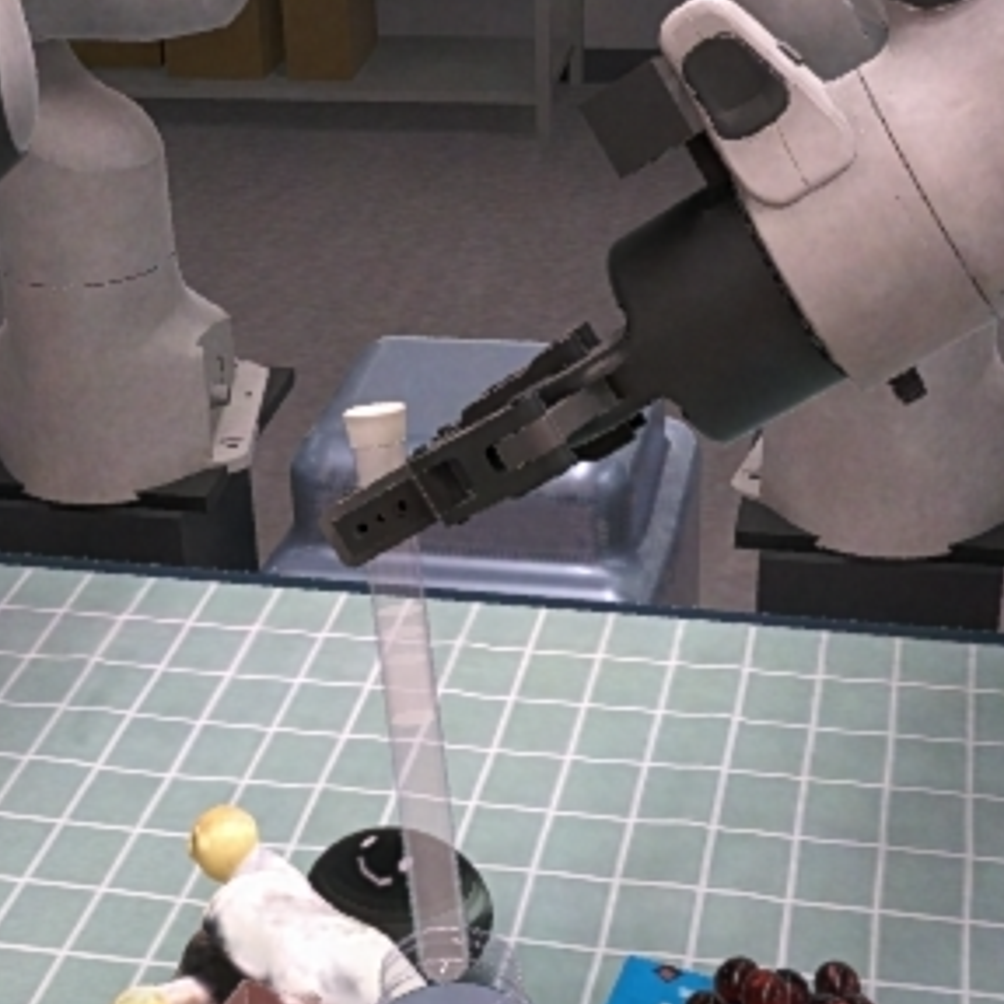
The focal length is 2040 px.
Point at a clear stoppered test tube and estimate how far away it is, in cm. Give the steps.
Position in the image: (400, 617)
Edge pixels: (391, 547), (446, 982)
Apparent size = sqrt((446 - 391)^2 + (982 - 547)^2) = 438 px
True size: about 15.9 cm
Depth = focal length * true size / apparent size = 2040 * 15.9 / 438 = 74.1 cm
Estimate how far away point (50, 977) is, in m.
0.899
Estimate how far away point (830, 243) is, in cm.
59.2
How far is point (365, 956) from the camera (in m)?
0.818
